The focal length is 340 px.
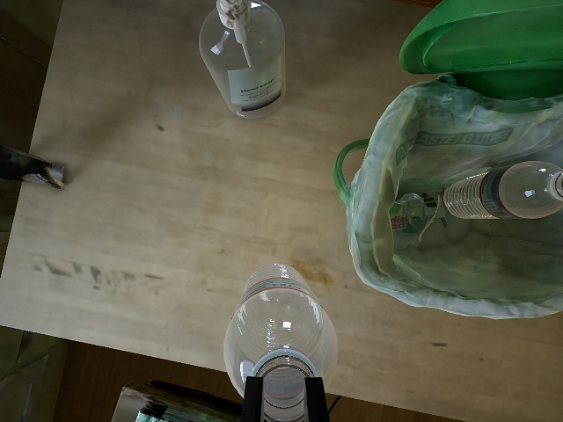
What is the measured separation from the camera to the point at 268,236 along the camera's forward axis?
51.6 centimetres

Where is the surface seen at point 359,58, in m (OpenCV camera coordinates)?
(0.120, -0.236, 0.524)

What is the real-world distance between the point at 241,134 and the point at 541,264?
0.412 m

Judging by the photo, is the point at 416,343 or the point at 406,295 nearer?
the point at 406,295

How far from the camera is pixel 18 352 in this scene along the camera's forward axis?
110.7 cm

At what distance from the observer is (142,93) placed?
1.717 feet

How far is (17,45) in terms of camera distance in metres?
0.860

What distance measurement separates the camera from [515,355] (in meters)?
0.509

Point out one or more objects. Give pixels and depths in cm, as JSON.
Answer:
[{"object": "open water bottle", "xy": [484, 192], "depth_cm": 39.6}, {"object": "pump soap bottle", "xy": [261, 70], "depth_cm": 36.1}, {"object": "crumpled plastic packaging", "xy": [401, 215], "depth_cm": 48.8}]

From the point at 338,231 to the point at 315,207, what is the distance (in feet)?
0.168

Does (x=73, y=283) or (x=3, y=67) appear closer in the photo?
(x=73, y=283)

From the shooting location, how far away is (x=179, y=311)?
51.2 cm

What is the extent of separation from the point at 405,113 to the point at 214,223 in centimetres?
32.6

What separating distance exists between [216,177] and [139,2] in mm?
300

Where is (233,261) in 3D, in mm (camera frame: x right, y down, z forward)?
(-73, 77, 515)

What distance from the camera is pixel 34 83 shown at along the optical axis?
3.116 ft

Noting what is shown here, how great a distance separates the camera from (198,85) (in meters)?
0.523

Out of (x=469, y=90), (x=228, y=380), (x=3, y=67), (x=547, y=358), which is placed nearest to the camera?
(x=469, y=90)
